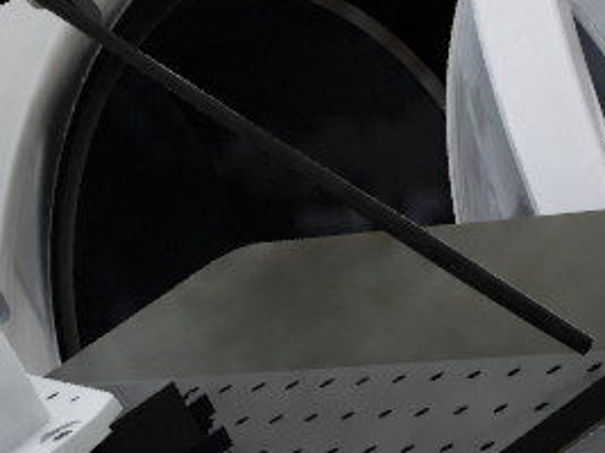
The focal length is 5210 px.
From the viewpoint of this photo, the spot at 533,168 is 246 cm away.
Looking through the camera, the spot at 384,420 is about 183 cm away.
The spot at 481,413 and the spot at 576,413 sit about 5 cm from each other.
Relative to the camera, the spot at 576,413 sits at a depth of 174 cm.
